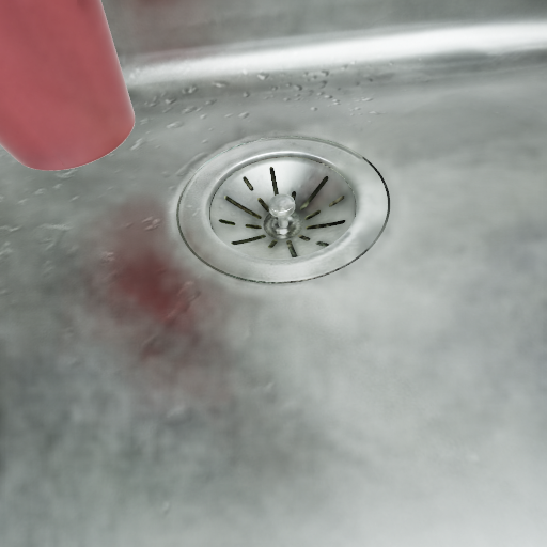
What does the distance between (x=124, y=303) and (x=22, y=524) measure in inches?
3.10

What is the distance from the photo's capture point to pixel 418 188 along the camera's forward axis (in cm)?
17.5

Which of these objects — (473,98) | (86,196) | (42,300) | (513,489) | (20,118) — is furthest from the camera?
(473,98)

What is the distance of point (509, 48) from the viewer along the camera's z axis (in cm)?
23.0

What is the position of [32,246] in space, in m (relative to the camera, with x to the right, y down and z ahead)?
(-0.125, -0.014, 0.170)

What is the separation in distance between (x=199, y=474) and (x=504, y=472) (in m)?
0.093

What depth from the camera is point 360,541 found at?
92mm

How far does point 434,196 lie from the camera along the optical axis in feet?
0.561

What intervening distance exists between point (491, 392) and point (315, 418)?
0.061 meters

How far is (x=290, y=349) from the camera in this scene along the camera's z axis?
12.8 centimetres

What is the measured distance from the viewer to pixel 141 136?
0.729 ft

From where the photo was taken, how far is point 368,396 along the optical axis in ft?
0.376

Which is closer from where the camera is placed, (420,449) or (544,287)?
(420,449)

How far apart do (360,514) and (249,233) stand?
140 mm

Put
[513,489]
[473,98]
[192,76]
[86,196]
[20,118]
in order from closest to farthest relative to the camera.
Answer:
1. [513,489]
2. [20,118]
3. [86,196]
4. [473,98]
5. [192,76]

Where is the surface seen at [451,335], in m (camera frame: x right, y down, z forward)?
(0.068, 0.024, 0.125)

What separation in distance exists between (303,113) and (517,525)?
0.743 ft

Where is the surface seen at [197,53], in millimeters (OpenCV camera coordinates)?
(-54, -155, 231)

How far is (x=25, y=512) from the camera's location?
10.2 cm

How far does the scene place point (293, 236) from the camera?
0.635ft

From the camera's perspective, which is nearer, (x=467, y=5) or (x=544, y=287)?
(x=544, y=287)

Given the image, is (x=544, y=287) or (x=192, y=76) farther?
(x=192, y=76)

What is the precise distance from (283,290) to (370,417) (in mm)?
61
